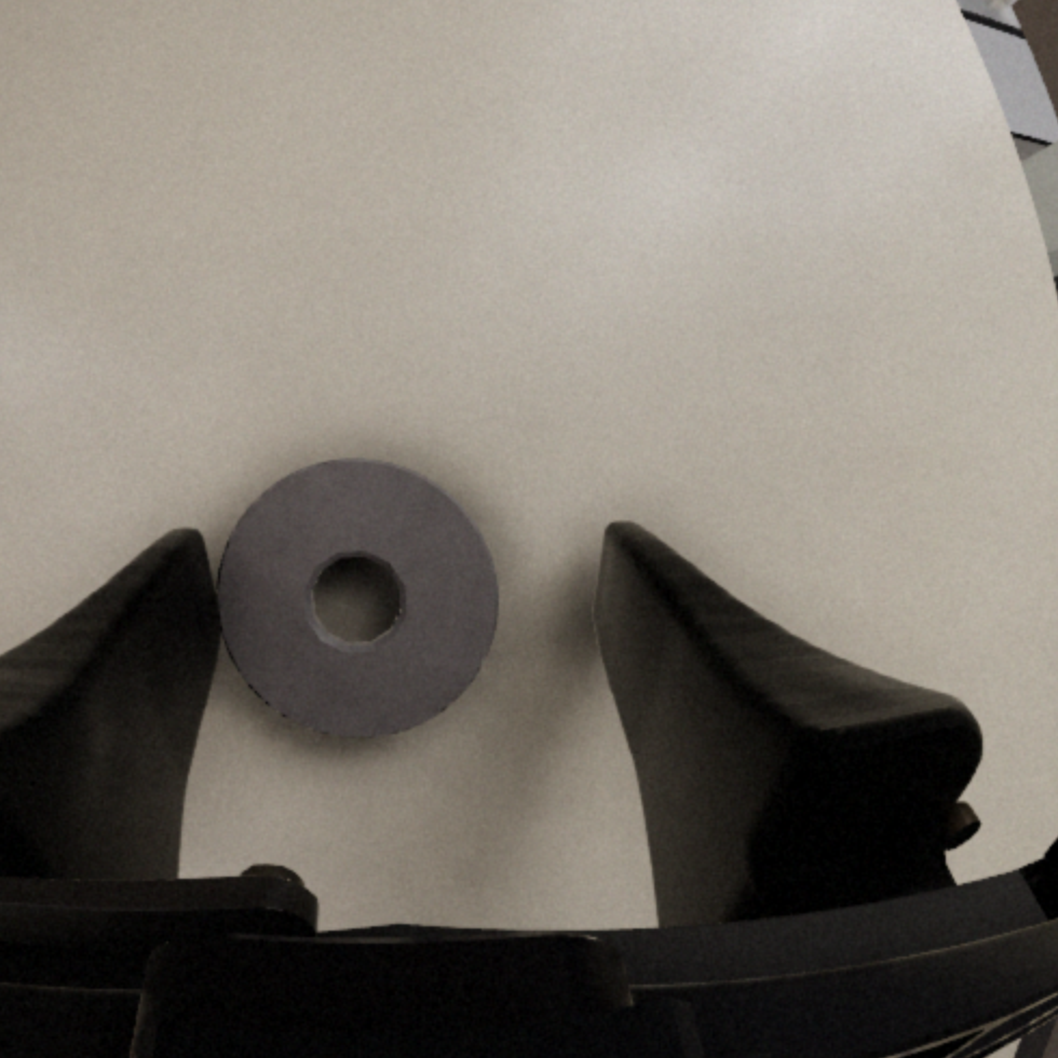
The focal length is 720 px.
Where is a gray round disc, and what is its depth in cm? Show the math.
Position in the image: (432, 545)
Edges: (257, 497), (457, 698)
Span in pixels = √((457 - 257)² + (698 - 497)²) = 284 px
Physical span ≈ 4.7 cm
Distance from the camera = focal length · physical span / span in pixels = 720 · 4.7 / 284 = 11.9 cm
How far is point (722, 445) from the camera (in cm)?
13.0
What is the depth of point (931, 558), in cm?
13.0
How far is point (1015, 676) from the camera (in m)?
0.130
